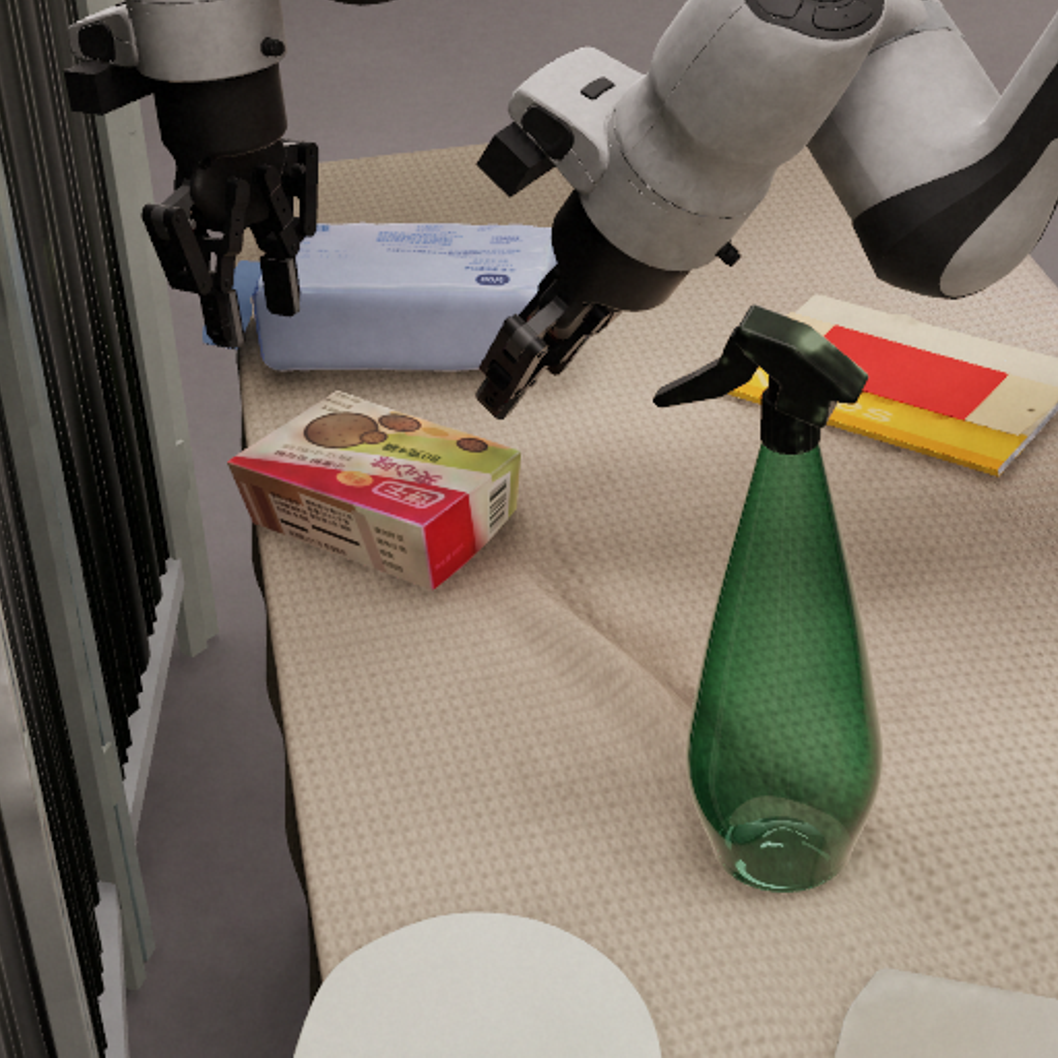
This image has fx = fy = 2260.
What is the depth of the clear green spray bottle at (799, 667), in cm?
108.3
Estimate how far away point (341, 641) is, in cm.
130.8
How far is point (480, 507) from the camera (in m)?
1.369
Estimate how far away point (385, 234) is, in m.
1.593
